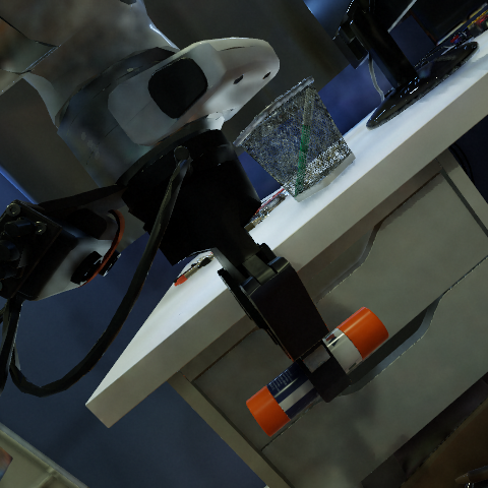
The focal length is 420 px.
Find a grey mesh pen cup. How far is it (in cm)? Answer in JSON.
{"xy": [323, 182], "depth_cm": 48.1}
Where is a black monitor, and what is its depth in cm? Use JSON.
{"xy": [345, 23], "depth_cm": 74.9}
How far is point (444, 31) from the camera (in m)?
0.956
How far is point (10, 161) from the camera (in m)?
0.938
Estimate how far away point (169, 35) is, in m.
0.981
